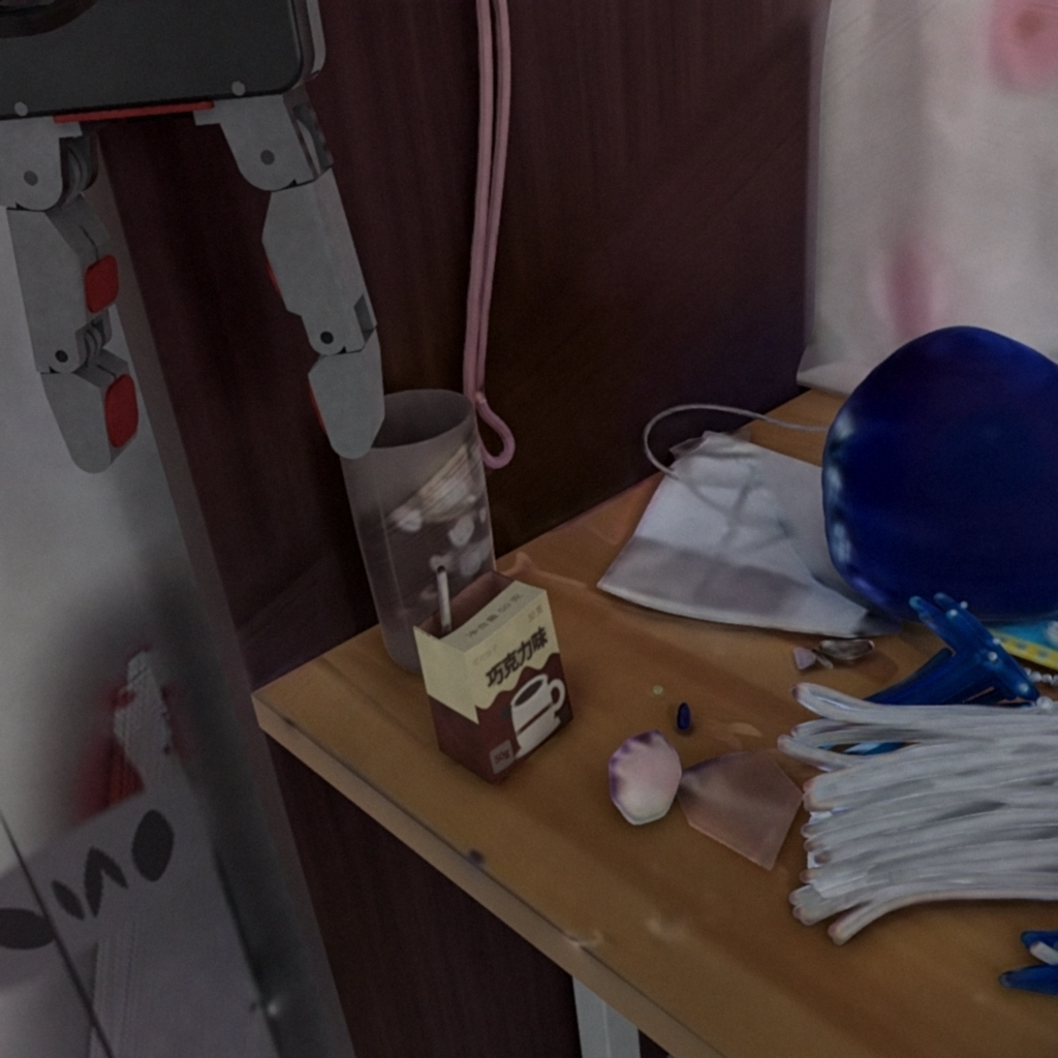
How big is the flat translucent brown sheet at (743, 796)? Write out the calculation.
Actual size ≈ 5.9 cm
Endpoints: (691, 766), (791, 824)
Apparent size = √((791 - 691)² + (824 - 766)²) = 116 px
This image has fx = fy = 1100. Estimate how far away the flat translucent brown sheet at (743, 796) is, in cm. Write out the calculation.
Depth = focal length × actual size / apparent size = 1100 × 5.9 / 116 = 55.9 cm
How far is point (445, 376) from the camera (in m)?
0.704
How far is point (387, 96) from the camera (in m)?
0.614
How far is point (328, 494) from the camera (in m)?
0.668
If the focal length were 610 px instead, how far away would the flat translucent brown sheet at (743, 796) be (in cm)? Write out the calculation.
Depth = focal length × actual size / apparent size = 610 × 5.9 / 116 = 31.0 cm
